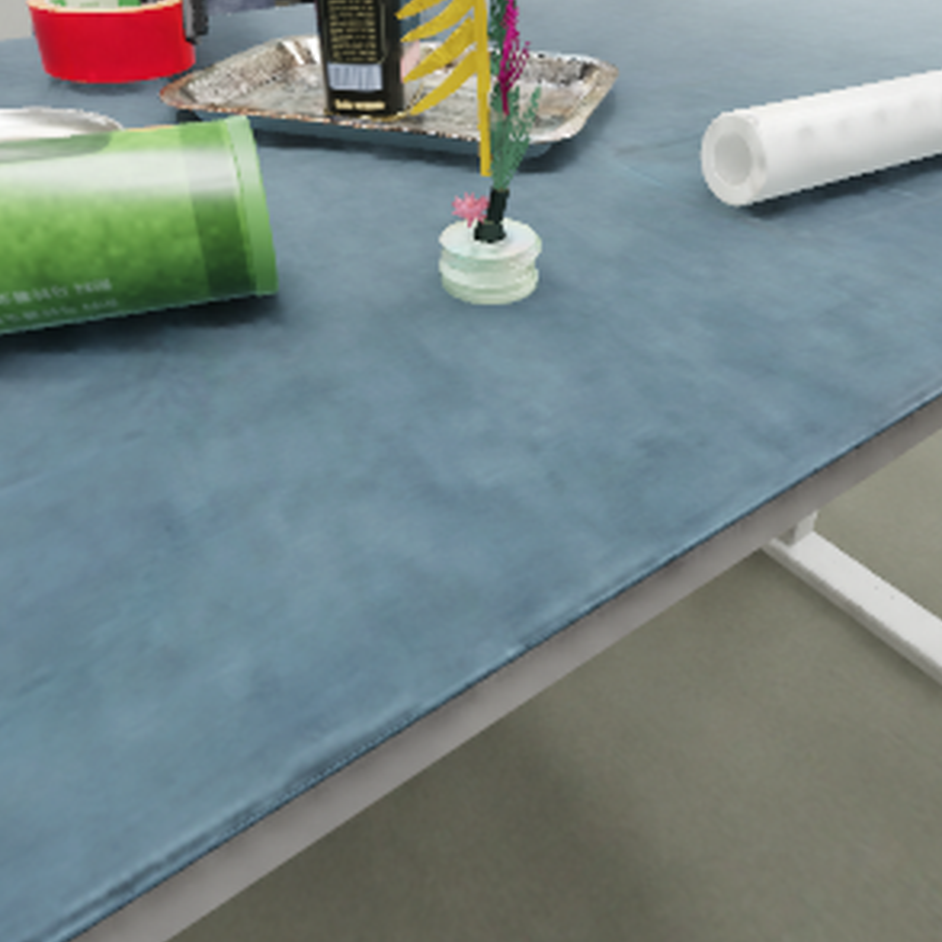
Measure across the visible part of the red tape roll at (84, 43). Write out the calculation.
Actual span ~ 9.4 cm
Opposite edges: (35, 40), (182, 27)
Span in the image = sqrt((182 - 35)**2 + (40 - 27)**2) = 148 px
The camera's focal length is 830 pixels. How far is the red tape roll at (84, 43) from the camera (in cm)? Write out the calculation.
Distance from the camera = focal length * actual span / span in the image = 830 * 9.4 / 148 = 52.7 cm
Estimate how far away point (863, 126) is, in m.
0.40
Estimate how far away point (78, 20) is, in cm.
53.4
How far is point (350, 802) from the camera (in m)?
0.18
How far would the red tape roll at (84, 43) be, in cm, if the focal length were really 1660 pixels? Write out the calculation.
Distance from the camera = focal length * actual span / span in the image = 1660 * 9.4 / 148 = 105.4 cm
